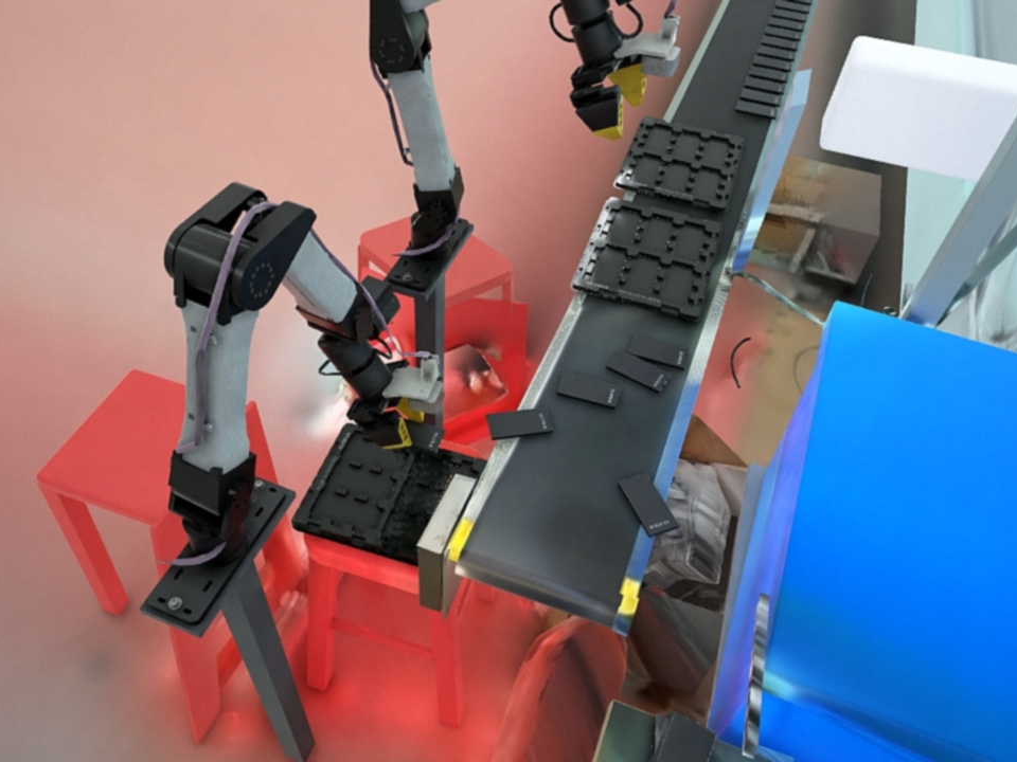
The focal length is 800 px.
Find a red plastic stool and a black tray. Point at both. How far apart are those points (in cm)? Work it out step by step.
Red plastic stool: at (445, 631), depth ≈ 135.6 cm
Black tray: at (662, 242), depth ≈ 143.6 cm
Difference in the image plane ≈ 77.5 cm
Depth difference = 143.6 - 135.6 = 8.0 cm
Total distance = √(difference in the image plane² + depth difference²) = √(77.5² + 8.0²) = 77.9 cm
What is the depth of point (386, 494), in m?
1.311
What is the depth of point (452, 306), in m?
1.663
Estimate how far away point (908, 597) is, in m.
0.838
